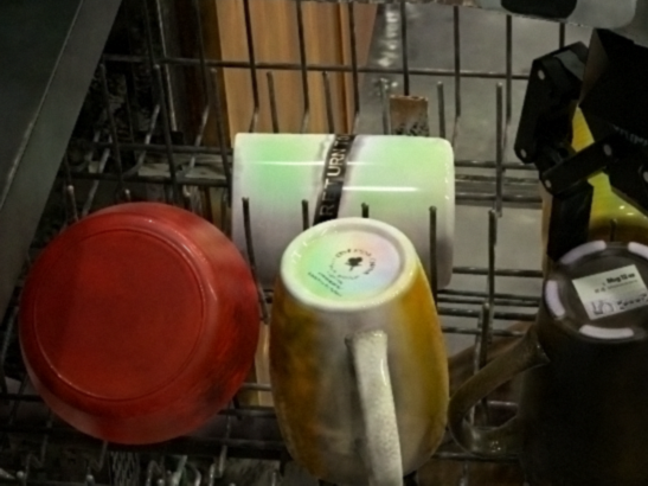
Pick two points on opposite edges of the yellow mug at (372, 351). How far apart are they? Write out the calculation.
True size ≈ 8.4 cm
Edge pixels: (269, 351), (445, 351)
Size in pixels = 445 − 269 = 176 px
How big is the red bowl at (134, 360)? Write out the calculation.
True size ≈ 11.8 cm
Edge pixels: (52, 409), (226, 236)
Size in pixels = √((226 − 52)² + (409 − 236)²) = 245 px
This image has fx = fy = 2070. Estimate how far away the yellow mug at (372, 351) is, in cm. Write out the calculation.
Distance from the camera = focal length × true size / size in pixels = 2070 × 8.4 / 176 = 98.8 cm
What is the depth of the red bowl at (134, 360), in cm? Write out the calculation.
Distance from the camera = focal length × true size / size in pixels = 2070 × 11.8 / 245 = 99.7 cm
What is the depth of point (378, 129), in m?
2.187
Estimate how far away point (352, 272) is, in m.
0.960
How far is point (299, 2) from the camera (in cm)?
121.3
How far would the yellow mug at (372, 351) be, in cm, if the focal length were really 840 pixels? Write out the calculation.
Distance from the camera = focal length × true size / size in pixels = 840 × 8.4 / 176 = 40.1 cm
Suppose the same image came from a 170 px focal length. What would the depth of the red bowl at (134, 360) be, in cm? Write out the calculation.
Distance from the camera = focal length × true size / size in pixels = 170 × 11.8 / 245 = 8.2 cm
